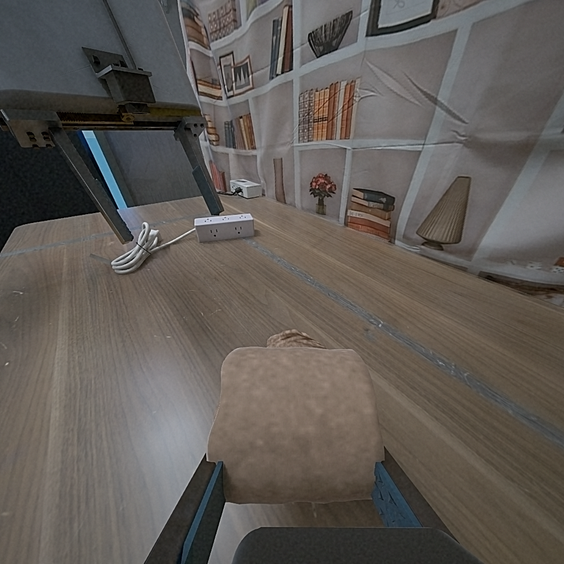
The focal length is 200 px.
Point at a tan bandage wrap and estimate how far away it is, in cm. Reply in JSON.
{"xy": [299, 433], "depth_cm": 8.3}
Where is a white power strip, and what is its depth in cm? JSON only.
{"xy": [221, 231], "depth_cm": 48.6}
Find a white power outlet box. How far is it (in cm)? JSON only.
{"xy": [250, 193], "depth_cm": 78.6}
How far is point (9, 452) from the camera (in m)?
0.172
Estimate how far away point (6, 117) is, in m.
0.129
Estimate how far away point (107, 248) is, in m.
0.460
